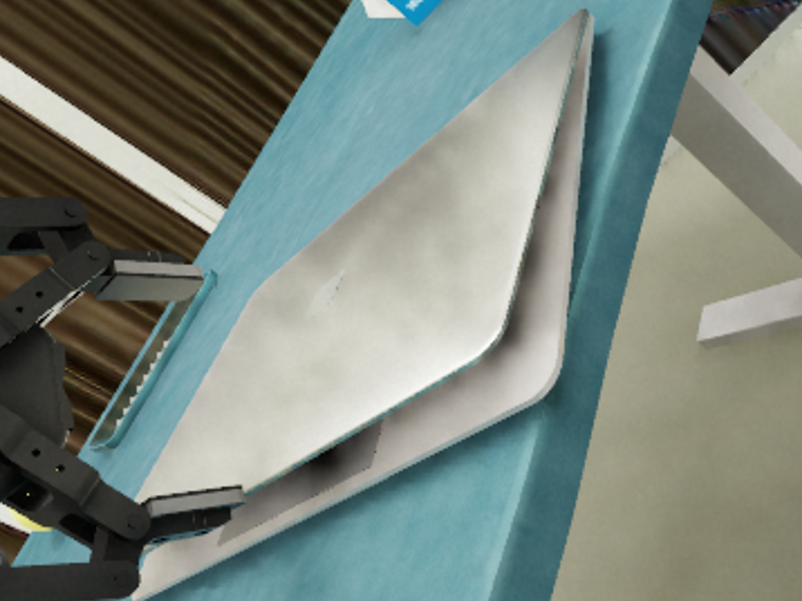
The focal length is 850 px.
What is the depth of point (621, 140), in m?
0.32
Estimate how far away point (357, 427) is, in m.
0.28
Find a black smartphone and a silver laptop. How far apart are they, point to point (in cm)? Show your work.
Black smartphone: at (166, 333), depth ≈ 76.0 cm
Silver laptop: at (395, 285), depth ≈ 33.2 cm
Difference across the image ≈ 25.3 cm
Depth difference = 76.0 - 33.2 = 42.8 cm
Straight-line distance = sqrt(difference across the image^2 + depth difference^2) = sqrt(25.3^2 + 42.8^2) = 49.7 cm
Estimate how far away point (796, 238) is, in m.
1.09
